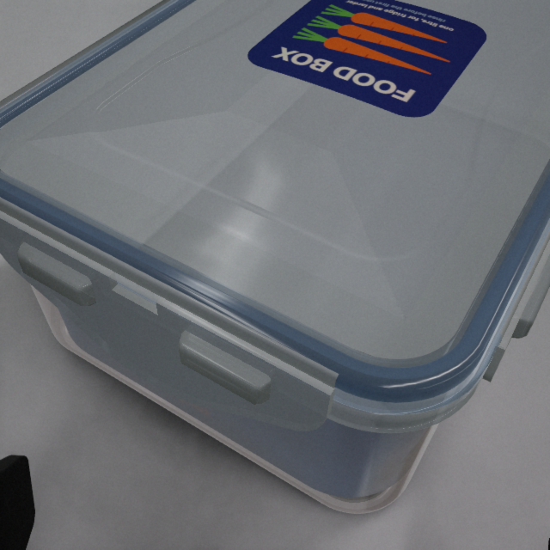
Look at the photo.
Q1. For this image, determine the depth of the spot at pixel <285, 70>.
[a] 8.0 cm [b] 16.1 cm
A1. [b]

Q2. Find the depth of the spot at pixel <45, 479>.
[a] 16.2 cm [b] 5.6 cm [c] 9.5 cm
A2. [a]

Q3. How far apart are the spot at pixel <455, 531> and the spot at pixel <45, 479> in real space, point to point?
[a] 6.1 cm [b] 3.7 cm [c] 10.2 cm
A3. [c]

Q4. Estimate how far from the lens the spot at pixel <137, 406> is.
[a] 5.1 cm [b] 32.9 cm [c] 9.5 cm [d] 17.7 cm
A4. [d]

Q5. Give me the depth of the spot at pixel <47, 356>.
[a] 1.8 cm [b] 8.5 cm [c] 3.9 cm [d] 18.7 cm
A5. [d]

Q6. is the spot at pixel <199, 491> further away than 40 cm from cam
[a] No [b] Yes
A6. [a]

Q7. Guess how far the spot at pixel <455, 531> is from the lens.
[a] 9.3 cm [b] 5.5 cm [c] 15.6 cm [d] 3.3 cm
A7. [c]

Q8. Depth to the spot at pixel <38, 438>, please.
[a] 37.0 cm [b] 7.8 cm [c] 3.6 cm [d] 17.0 cm
A8. [d]

